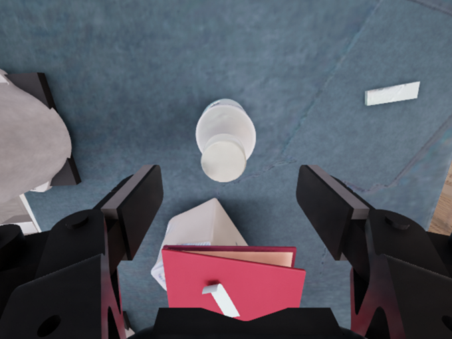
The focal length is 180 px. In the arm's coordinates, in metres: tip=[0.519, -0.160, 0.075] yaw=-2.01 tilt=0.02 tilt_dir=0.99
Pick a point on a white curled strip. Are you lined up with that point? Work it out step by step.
White curled strip: at (214, 290)
Where the gripper would land: (229, 160)
Gap right in the picture ≈ -0.013 m
Gap up in the picture ≈ -0.162 m
Picture right, in the arm's axes = (cos(yaw), sin(yaw)) = (cos(-2.01), sin(-2.01)) = (-0.425, -0.905)
Picture up, in the arm's axes = (-sin(yaw), cos(yaw)) = (0.905, -0.425)
Move = gap right × picture right + gap up × picture up = -0.013 × (-0.425, -0.905) + (-0.162) × (0.905, -0.425) = (-0.141, 0.081) m
New position = tip + move = (0.519, -0.160) + (-0.141, 0.081) = (0.378, -0.079) m
Length of the move = √((-0.141)² + 0.081²) = 0.163 m
Lined up (within 0.02 m)? 0.163 ≥ 0.02, so no
